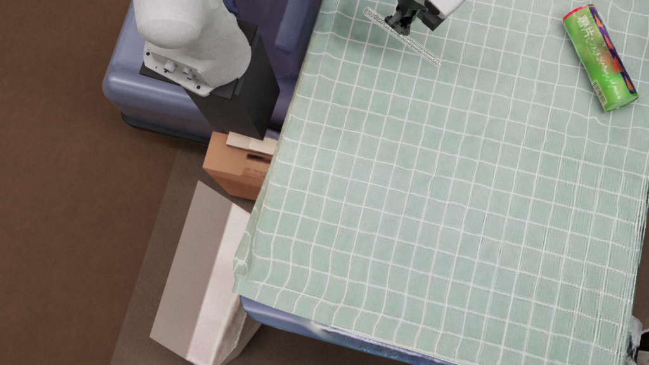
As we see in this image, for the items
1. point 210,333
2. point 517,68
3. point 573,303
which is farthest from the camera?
point 210,333

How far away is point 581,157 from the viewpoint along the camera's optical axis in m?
1.280

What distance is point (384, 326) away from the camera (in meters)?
1.232

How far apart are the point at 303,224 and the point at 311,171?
0.352 feet

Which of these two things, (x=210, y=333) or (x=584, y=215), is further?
(x=210, y=333)

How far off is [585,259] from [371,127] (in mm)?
476

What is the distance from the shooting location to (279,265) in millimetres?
1269

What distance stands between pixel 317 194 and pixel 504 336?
17.30 inches

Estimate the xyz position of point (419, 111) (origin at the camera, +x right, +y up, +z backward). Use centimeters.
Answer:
(19.0, 14.1, -132.0)

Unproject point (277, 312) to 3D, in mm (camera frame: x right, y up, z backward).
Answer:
(-90, -247, -1254)

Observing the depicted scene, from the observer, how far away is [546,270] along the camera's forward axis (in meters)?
1.235

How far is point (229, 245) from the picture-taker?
1710 mm

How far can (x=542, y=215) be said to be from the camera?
4.131 ft

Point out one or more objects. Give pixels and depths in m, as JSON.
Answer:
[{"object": "long clear cylinder", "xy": [415, 47], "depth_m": 1.331}, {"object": "green cylindrical can", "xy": [601, 64], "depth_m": 1.256}]

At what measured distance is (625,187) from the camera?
1260 mm

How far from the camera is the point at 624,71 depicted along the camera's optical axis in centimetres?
125.2

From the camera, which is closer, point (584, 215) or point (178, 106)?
point (584, 215)

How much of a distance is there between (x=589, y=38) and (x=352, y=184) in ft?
1.750
